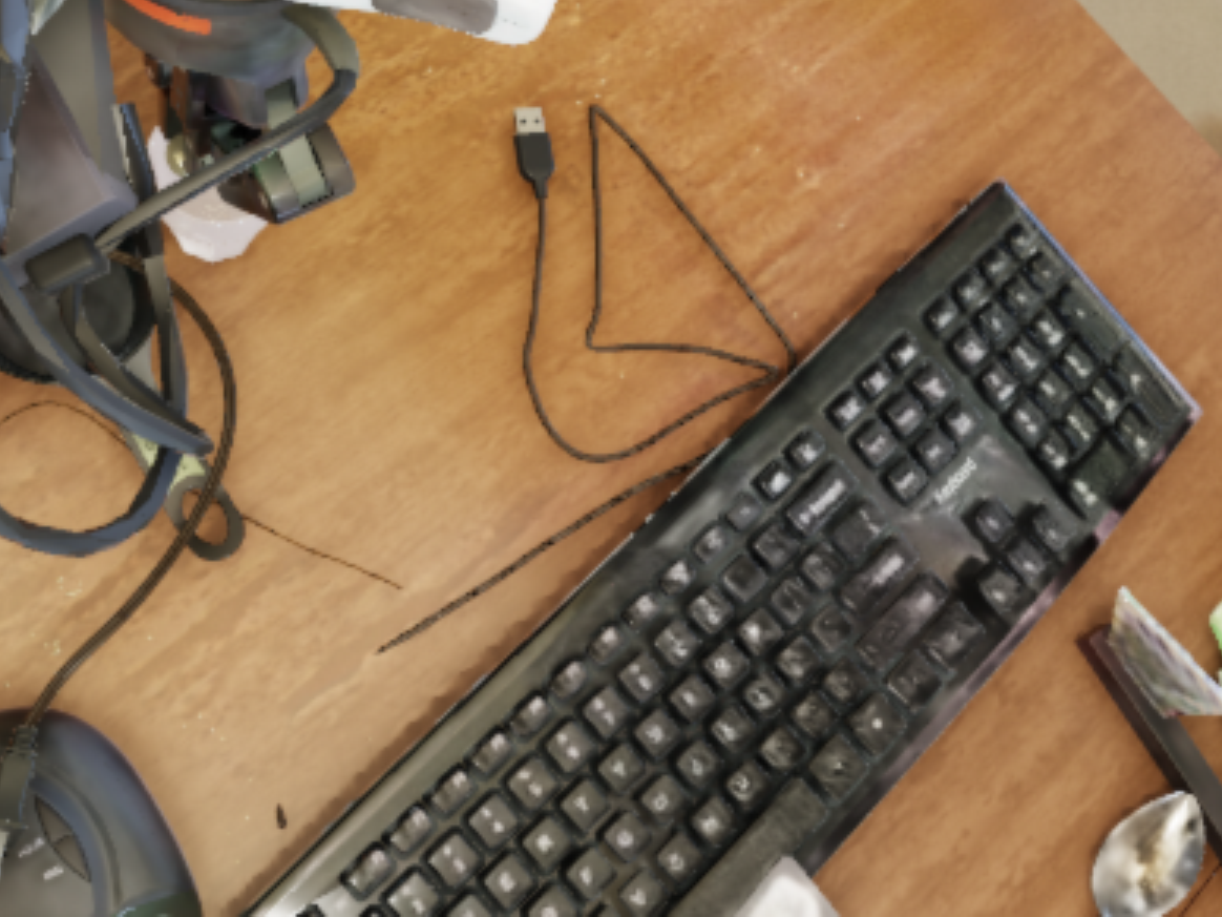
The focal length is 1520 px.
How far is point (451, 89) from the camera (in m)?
0.66
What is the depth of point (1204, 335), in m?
0.70
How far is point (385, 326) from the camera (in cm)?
61.6
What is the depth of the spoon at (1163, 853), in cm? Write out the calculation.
Actual span ≈ 4.3 cm
Endpoints: (1096, 853), (1202, 853)
Span in pixels = 1202 - 1096 = 106 px
Depth = focal length × actual span / span in pixels = 1520 × 4.3 / 106 = 61.7 cm
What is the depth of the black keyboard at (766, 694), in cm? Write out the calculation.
Actual span ≈ 14.2 cm
Endpoints: (620, 545), (876, 806)
Span in pixels = √((876 - 620)² + (806 - 545)²) = 366 px
Depth = focal length × actual span / span in pixels = 1520 × 14.2 / 366 = 59.0 cm
